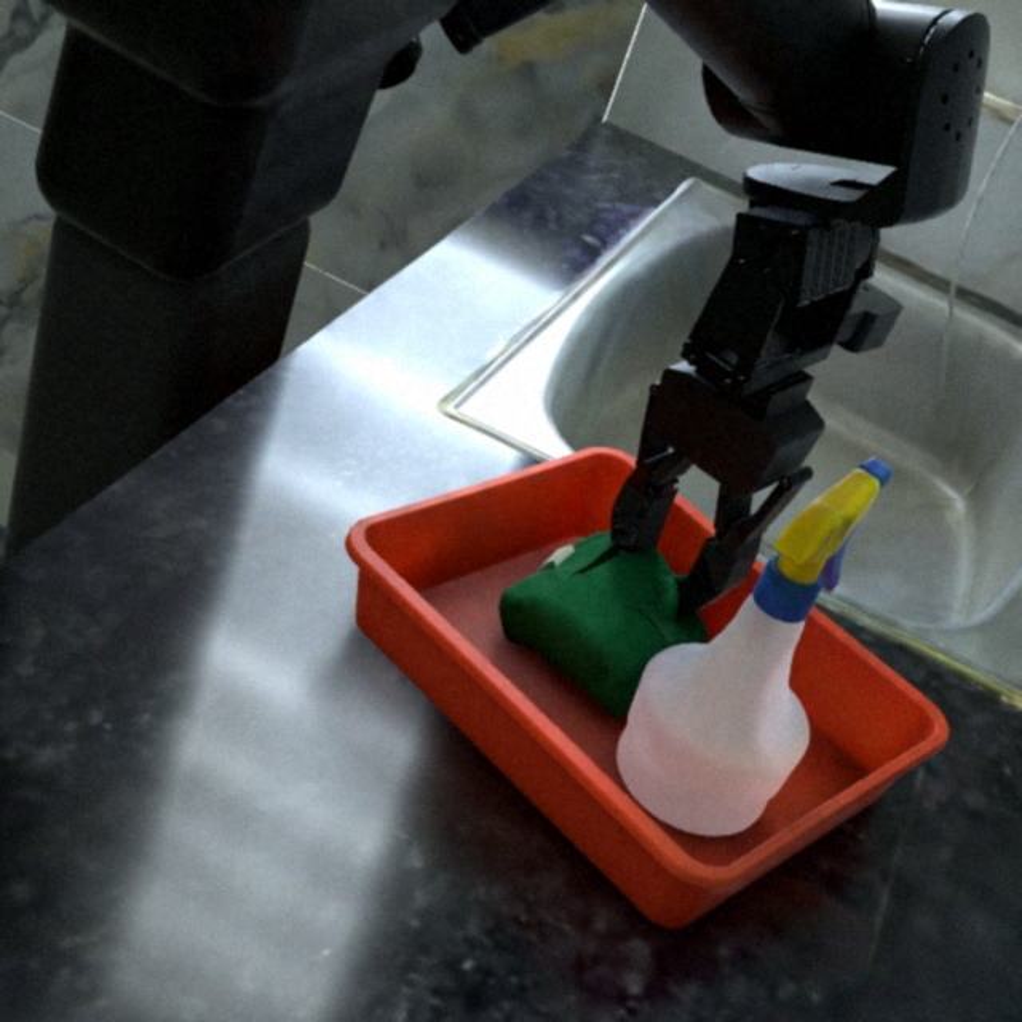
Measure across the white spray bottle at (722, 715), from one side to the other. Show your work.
Actual size ≈ 9.5 cm
Opposite edges: (641, 674), (802, 756)
Size in pixels = √((802 − 641)² + (756 − 674)²) = 181 px
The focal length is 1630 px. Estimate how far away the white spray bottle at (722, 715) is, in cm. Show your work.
Distance from the camera = focal length × actual size ÷ size in pixels = 1630 × 9.5 ÷ 181 = 85.6 cm
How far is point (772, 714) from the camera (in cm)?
85.6
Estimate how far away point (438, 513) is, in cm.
95.6
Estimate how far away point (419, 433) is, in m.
1.121
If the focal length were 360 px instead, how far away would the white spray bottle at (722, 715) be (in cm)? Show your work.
Distance from the camera = focal length × actual size ÷ size in pixels = 360 × 9.5 ÷ 181 = 18.9 cm
